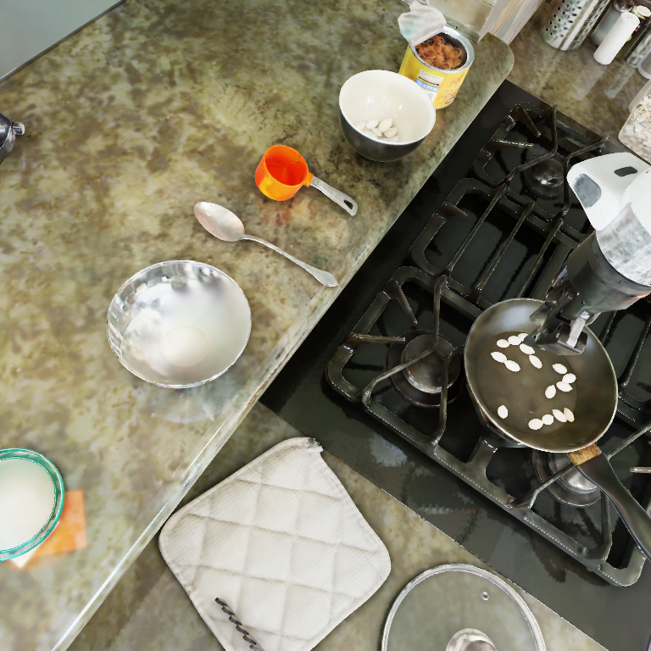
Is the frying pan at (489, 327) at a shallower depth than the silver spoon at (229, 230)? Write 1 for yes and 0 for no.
0
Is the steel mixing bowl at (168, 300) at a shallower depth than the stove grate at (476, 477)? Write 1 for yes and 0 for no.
1
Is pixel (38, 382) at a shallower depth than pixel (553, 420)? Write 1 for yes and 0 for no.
1
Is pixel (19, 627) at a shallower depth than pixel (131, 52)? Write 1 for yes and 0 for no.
1
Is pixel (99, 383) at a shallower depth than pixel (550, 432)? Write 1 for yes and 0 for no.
1
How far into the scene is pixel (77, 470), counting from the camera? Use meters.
0.471
